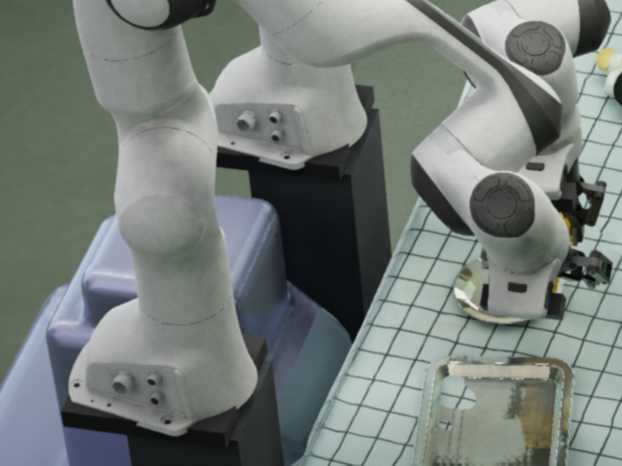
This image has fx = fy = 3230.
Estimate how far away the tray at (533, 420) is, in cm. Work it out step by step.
Physical size ≈ 17.9 cm
Opposite edges: (419, 410), (571, 410)
Size in the image = 571 - 419 = 152 px
Depth = focal length × physical size / size in the image = 3230 × 17.9 / 152 = 380.4 cm
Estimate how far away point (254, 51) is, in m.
4.20
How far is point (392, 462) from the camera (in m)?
3.75
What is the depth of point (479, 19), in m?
3.73
